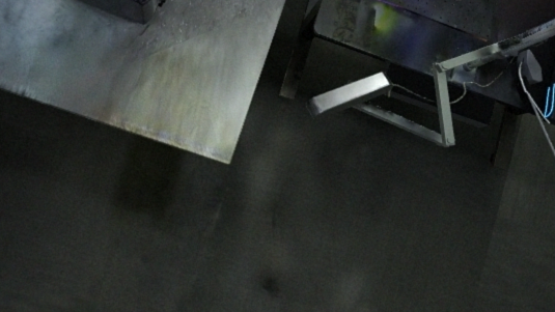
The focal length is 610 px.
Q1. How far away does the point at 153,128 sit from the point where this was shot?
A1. Estimated at 1.53 m.

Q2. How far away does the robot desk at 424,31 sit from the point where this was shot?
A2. Estimated at 1.67 m.

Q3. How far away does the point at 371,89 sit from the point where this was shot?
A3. Estimated at 1.11 m.

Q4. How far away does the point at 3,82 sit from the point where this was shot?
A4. Estimated at 1.48 m.

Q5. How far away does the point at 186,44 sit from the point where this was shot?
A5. Estimated at 1.56 m.

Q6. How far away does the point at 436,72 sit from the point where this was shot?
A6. Estimated at 1.27 m.

